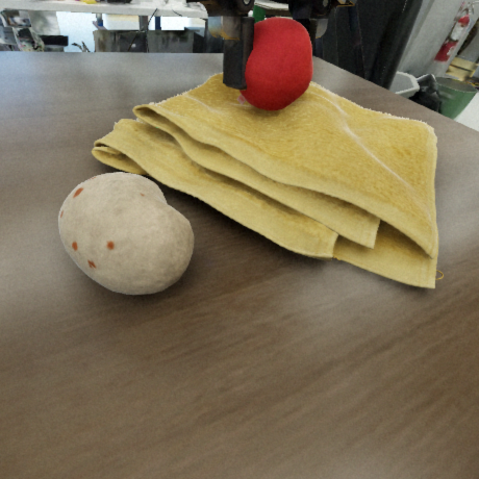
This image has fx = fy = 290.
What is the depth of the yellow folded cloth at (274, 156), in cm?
16.1
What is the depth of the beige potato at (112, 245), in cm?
9.4
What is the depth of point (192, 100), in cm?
18.6
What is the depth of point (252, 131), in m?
0.18
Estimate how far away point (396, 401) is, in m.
0.09
